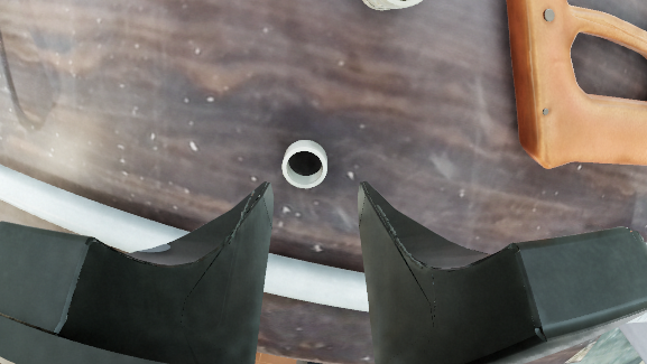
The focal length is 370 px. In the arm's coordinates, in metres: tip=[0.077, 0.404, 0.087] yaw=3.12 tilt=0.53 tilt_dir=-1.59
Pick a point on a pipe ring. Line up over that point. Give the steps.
Pipe ring: at (292, 177)
Where the gripper would land: (315, 152)
Gap right in the picture ≈ -0.012 m
Gap up in the picture ≈ -0.014 m
Picture right, in the arm's axes = (cos(yaw), sin(yaw)) = (cos(3.12), sin(3.12)) = (-1.000, 0.022)
Picture up, in the arm's axes = (-sin(yaw), cos(yaw)) = (-0.022, -1.000)
Move = gap right × picture right + gap up × picture up = -0.012 × (-1.000, 0.022) + (-0.014) × (-0.022, -1.000) = (0.012, 0.014) m
Goal = tip + move = (0.077, 0.404) + (0.012, 0.014) = (0.089, 0.418) m
Length of the move = √(0.012² + 0.014²) = 0.018 m
Already lined up (within 0.02 m)? 0.018 < 0.02, so yes
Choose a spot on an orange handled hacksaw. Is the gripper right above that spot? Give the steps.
Orange handled hacksaw: at (563, 136)
Where the gripper would land: (315, 152)
Gap right in the picture ≈ 0.121 m
Gap up in the picture ≈ 0.012 m
Picture right, in the arm's axes = (cos(yaw), sin(yaw)) = (cos(3.12), sin(3.12)) = (-1.000, 0.022)
Picture up, in the arm's axes = (-sin(yaw), cos(yaw)) = (-0.022, -1.000)
Move = gap right × picture right + gap up × picture up = 0.121 × (-1.000, 0.022) + 0.012 × (-0.022, -1.000) = (-0.121, -0.009) m
Goal = tip + move = (0.077, 0.404) + (-0.121, -0.009) = (-0.044, 0.395) m
Length of the move = √((-0.121)² + (-0.009)²) = 0.121 m
Lined up (within 0.02 m)? 0.121 ≥ 0.02, so no
